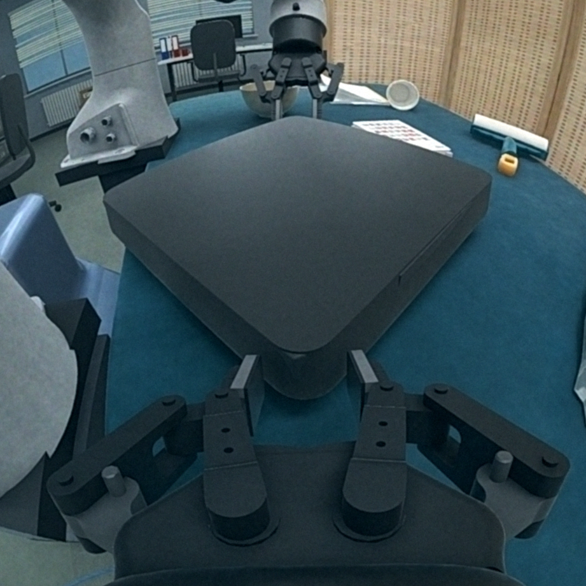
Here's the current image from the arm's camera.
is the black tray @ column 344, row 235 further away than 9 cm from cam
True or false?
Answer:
True
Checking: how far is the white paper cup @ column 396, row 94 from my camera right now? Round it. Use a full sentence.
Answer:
The camera sees the white paper cup @ column 396, row 94 at a depth of 70 cm.
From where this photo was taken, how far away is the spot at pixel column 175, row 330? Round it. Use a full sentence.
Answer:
The spot at pixel column 175, row 330 has a depth from the camera of 22 cm.
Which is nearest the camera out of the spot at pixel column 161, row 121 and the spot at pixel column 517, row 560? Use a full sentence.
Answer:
In this photo, of the spot at pixel column 161, row 121 and the spot at pixel column 517, row 560, the one closer to the camera is the spot at pixel column 517, row 560.
